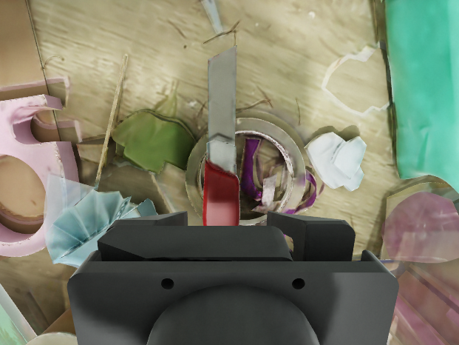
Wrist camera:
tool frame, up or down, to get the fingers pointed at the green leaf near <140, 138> It's up.
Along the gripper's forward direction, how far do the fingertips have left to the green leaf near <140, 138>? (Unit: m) Around 0.047 m to go.
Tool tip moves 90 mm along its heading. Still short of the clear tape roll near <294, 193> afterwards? No.
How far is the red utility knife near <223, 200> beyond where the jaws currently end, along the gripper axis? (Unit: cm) About 1.4 cm.
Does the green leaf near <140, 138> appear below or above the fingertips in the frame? In the frame, the green leaf near <140, 138> is above the fingertips.
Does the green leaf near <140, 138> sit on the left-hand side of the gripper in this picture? Yes.
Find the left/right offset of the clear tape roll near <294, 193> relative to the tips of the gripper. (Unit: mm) My estimate is 55 mm to the right.
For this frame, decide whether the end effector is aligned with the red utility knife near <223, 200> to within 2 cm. Yes.
